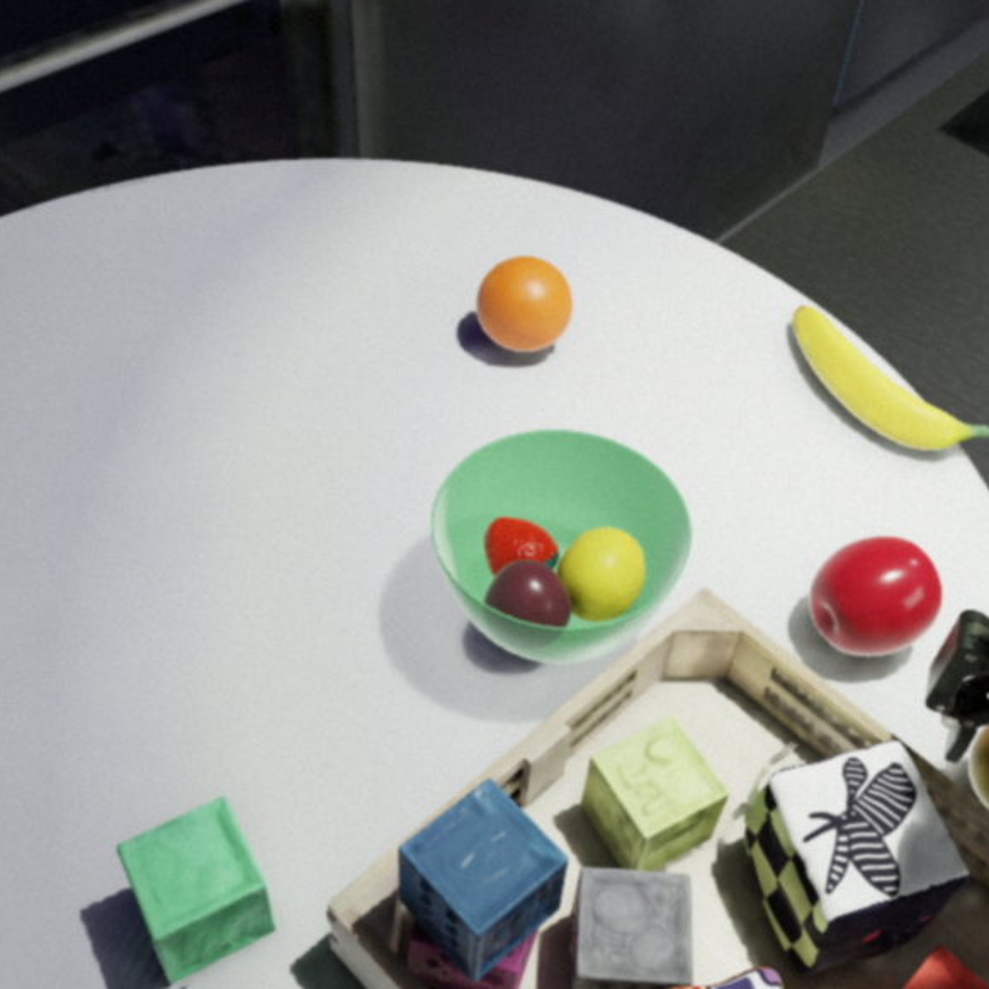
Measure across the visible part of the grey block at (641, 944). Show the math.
Real span ≈ 6.1 cm
Edge pixels: (569, 941), (691, 947)
Apparent span = √((691 - 569)² + (947 - 941)²) = 122 px
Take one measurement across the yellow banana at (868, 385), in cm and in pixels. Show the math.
Real span ≈ 15.1 cm
Edge pixels: (795, 336), (953, 443)
Apparent span = √((953 - 795)² + (443 - 336)²) = 191 px
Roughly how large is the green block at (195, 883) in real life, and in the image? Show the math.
Real span ≈ 7.4 cm
Edge pixels: (166, 821), (228, 954)
Apparent span = √((228 - 166)² + (954 - 821)²) = 147 px
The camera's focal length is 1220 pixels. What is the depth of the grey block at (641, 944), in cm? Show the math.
Distance = focal length × real span / apparent span = 1220 × 6.1 / 122 = 61.0 cm
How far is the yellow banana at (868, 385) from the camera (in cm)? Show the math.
Distance = focal length × real span / apparent span = 1220 × 15.1 / 191 = 96.5 cm
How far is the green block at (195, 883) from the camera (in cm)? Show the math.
Distance = focal length × real span / apparent span = 1220 × 7.4 / 147 = 61.4 cm
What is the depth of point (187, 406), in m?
0.854
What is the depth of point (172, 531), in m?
0.779
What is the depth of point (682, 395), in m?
0.919
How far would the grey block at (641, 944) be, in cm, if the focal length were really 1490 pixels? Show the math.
Distance = focal length × real span / apparent span = 1490 × 6.1 / 122 = 74.5 cm
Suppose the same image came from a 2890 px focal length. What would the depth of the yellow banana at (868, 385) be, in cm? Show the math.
Distance = focal length × real span / apparent span = 2890 × 15.1 / 191 = 228.5 cm
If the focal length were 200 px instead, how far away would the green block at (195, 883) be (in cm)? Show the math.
Distance = focal length × real span / apparent span = 200 × 7.4 / 147 = 10.1 cm
